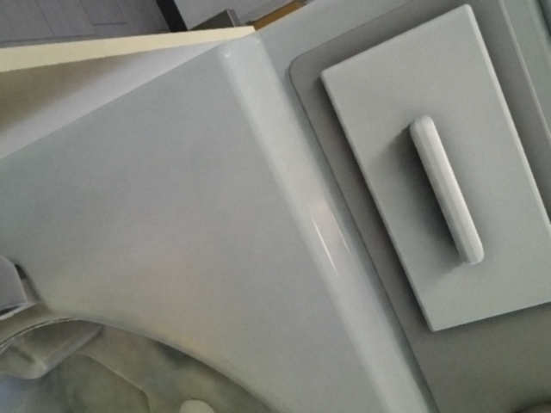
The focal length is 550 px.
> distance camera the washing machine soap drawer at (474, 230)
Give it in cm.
approximately 17.7 centimeters
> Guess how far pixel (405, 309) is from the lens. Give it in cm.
approximately 20.5 centimeters
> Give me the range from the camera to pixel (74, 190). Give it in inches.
approximately 8.2 inches
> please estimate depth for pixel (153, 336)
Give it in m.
approximately 0.222 meters
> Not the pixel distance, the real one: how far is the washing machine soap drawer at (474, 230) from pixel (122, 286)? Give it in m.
approximately 0.132 meters
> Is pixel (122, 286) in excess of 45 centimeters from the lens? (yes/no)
no
